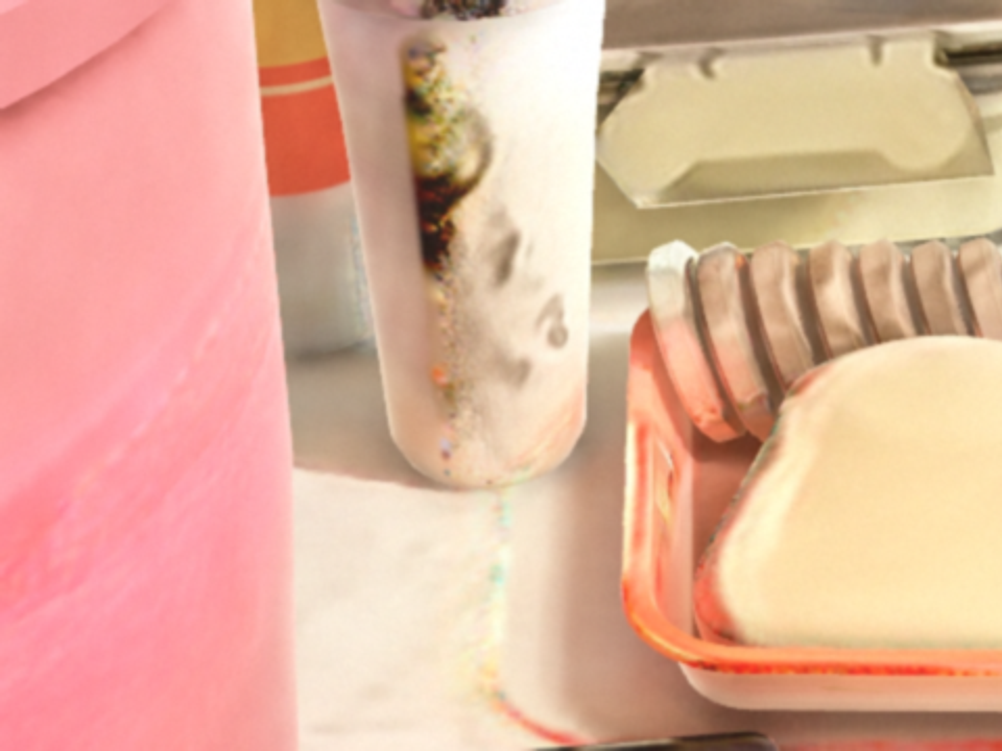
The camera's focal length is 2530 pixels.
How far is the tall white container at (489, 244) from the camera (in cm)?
70.7
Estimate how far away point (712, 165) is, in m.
0.773
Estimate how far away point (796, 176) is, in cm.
77.7
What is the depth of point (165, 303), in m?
0.431
